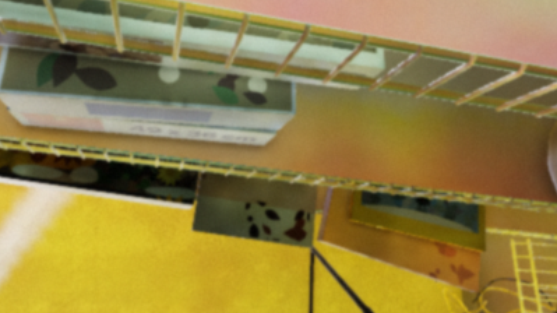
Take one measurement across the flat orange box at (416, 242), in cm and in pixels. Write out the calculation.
Real size ≈ 29.7 cm
Edges: (322, 211), (479, 263)
Size in the image = √((479 − 322)² + (263 − 211)²) = 165 px
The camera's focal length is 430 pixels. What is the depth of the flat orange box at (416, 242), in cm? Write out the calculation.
Distance = focal length × real size / size in the image = 430 × 29.7 / 165 = 77.4 cm
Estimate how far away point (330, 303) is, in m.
1.324
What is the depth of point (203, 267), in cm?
128.2
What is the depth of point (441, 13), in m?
0.188
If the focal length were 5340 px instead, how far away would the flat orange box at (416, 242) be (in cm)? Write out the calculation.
Distance = focal length × real size / size in the image = 5340 × 29.7 / 165 = 961.2 cm
